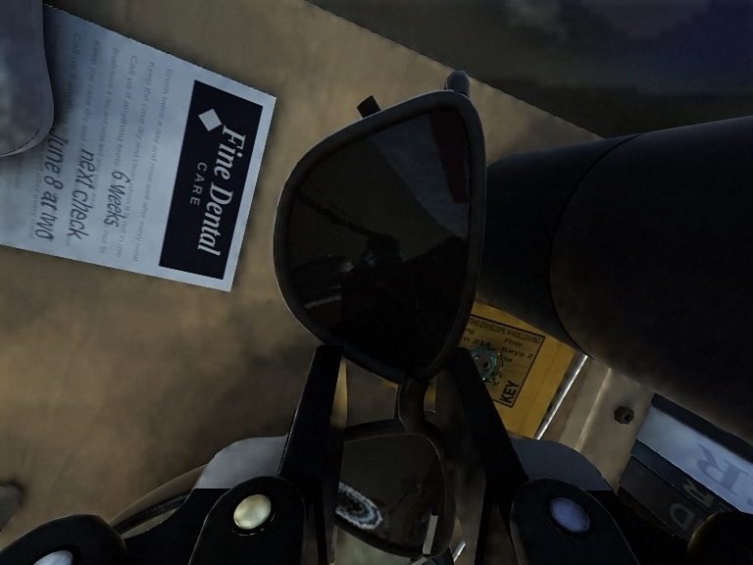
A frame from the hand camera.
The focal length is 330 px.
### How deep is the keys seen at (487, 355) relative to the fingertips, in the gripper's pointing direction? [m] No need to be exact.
0.11m

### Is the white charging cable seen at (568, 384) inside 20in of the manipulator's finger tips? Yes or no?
Yes

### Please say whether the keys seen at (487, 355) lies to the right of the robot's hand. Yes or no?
Yes

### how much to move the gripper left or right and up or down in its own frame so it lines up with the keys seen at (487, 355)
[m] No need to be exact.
Right: 0.07m, down: 0.06m

